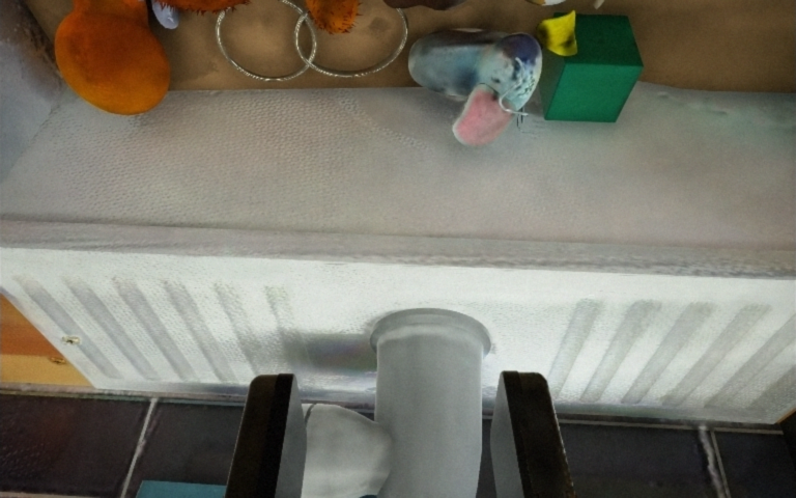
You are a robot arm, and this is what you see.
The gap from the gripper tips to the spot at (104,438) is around 22.8 cm.
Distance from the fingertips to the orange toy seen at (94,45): 17.2 cm.
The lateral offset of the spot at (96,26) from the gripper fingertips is 10.4 cm left.
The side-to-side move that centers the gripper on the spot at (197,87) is 8.7 cm left.
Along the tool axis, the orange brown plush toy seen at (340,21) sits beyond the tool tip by 12.3 cm.
